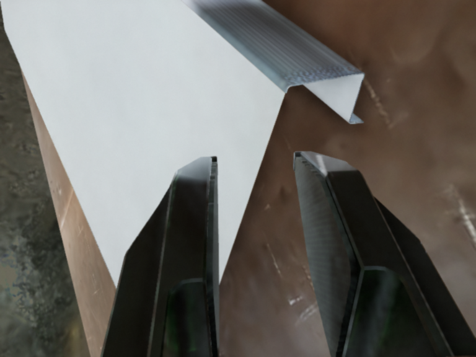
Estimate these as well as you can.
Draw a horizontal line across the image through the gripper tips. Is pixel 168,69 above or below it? above
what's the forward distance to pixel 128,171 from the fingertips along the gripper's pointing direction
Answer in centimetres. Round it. 17 cm
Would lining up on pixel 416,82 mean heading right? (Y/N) Y
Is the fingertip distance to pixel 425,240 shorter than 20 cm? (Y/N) Y
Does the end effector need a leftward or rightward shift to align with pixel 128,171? left
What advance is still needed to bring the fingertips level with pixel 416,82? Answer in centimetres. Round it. 6 cm
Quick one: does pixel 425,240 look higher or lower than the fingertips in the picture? lower
